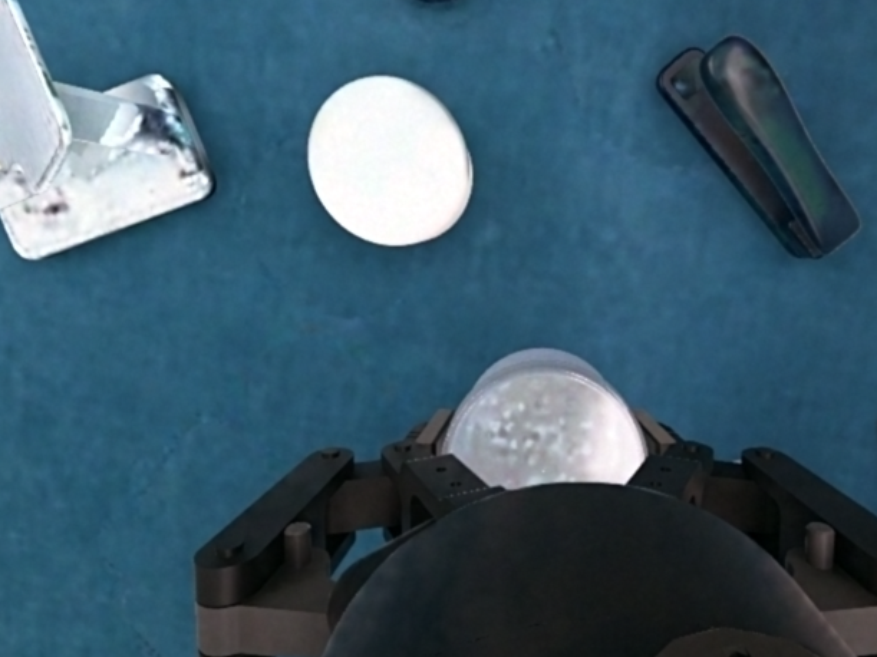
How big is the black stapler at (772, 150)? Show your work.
Physical size ≈ 12.2 cm
Edges: (689, 47), (845, 241)
Size in the image = √((845 - 689)² + (241 - 47)²) = 249 px
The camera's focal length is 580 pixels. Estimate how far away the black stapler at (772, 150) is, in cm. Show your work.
Distance from the camera = focal length × physical size / size in the image = 580 × 12.2 / 249 = 28.4 cm
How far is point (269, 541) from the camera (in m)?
0.111
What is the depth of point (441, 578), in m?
0.062
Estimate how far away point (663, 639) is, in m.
0.047
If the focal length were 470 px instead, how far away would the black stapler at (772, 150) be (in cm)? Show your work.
Distance from the camera = focal length × physical size / size in the image = 470 × 12.2 / 249 = 23.0 cm
